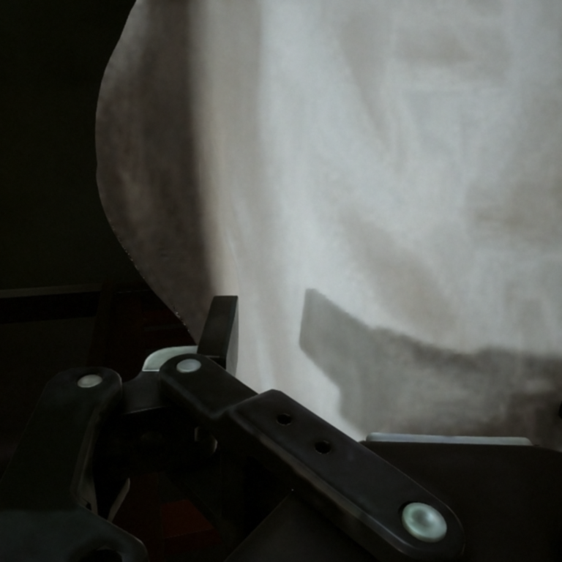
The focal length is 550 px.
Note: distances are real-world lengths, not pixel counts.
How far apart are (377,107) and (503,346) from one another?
7.0 centimetres

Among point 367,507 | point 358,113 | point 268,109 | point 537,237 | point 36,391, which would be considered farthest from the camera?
point 36,391

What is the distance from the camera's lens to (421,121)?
0.136 metres

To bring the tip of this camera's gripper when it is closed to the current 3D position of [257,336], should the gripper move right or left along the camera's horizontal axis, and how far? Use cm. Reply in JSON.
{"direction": "left", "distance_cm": 3.9}

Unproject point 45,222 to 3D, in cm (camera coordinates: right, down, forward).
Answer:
(-42.0, -10.5, 97.4)

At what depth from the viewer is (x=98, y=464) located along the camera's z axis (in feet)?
0.356

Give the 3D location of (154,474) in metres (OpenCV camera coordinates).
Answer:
(-0.096, 0.146, 0.412)

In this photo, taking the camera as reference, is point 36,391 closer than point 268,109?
No

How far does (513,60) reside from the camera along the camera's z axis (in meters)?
0.123

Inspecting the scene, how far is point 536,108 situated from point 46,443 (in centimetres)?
12.1

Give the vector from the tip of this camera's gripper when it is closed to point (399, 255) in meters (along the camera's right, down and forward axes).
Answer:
(0.002, -0.016, -0.027)

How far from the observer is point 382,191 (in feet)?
0.479

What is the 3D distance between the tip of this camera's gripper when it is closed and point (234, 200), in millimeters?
83

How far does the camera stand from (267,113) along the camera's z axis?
18.8 cm

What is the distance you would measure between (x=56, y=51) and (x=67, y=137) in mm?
141

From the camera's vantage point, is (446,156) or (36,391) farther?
(36,391)

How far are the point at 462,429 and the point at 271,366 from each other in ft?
0.271

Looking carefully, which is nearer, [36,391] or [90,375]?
[90,375]

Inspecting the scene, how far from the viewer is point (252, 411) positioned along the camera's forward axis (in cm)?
9.1

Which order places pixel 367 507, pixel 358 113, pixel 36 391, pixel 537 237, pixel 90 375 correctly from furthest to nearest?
pixel 36 391
pixel 358 113
pixel 537 237
pixel 90 375
pixel 367 507

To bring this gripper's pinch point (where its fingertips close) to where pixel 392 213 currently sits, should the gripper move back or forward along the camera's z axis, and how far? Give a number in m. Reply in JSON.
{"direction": "back", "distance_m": 0.027}

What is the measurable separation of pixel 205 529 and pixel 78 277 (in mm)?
746

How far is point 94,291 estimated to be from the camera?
2.971 ft

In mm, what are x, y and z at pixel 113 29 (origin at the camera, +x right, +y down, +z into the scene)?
(-287, -430, 932)

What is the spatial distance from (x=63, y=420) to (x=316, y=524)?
0.154ft

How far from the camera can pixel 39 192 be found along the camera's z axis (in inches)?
37.81

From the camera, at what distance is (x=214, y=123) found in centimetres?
23.3
